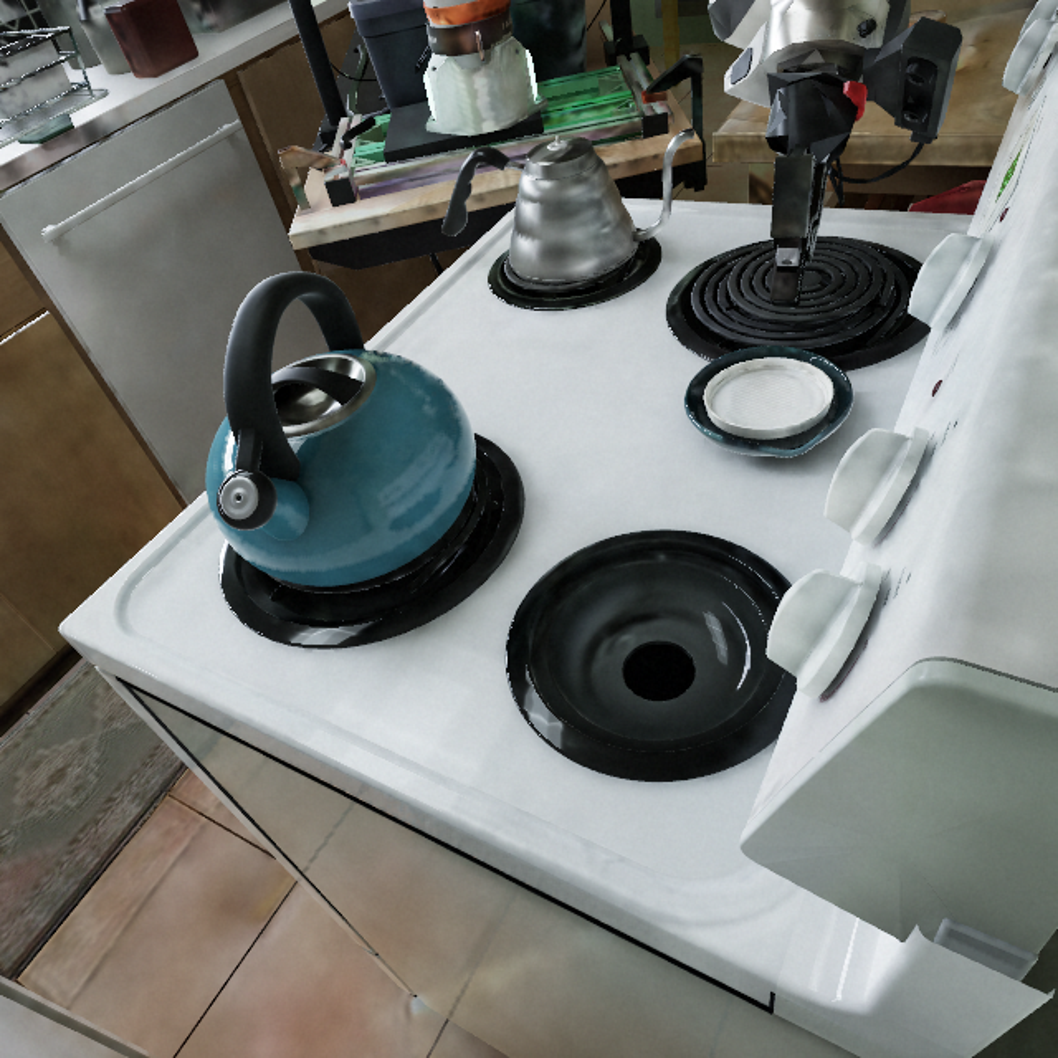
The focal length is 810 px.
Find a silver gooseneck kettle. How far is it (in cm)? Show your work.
Location: (587, 235)
Edge pixels: (566, 162), (576, 280)
Apparent size = sqrt((576 - 566)^2 + (280 - 162)^2) = 118 px
Actual size: about 11.1 cm
Distance = focal length * actual size / apparent size = 810 * 11.1 / 118 = 76.2 cm
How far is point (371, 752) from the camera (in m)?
0.483
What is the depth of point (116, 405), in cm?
177.2
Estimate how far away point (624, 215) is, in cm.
83.4
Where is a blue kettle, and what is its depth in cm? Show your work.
Location: (409, 470)
Edge pixels: (224, 362), (430, 546)
Apparent size = sqrt((430 - 224)^2 + (546 - 362)^2) = 276 px
Actual size: about 17.7 cm
Distance = focal length * actual size / apparent size = 810 * 17.7 / 276 = 51.9 cm
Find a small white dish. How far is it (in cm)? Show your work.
Location: (733, 395)
Edge pixels: (704, 399), (831, 399)
Apparent size = 831 - 704 = 127 px
Actual size: about 9.5 cm
Distance = focal length * actual size / apparent size = 810 * 9.5 / 127 = 60.6 cm
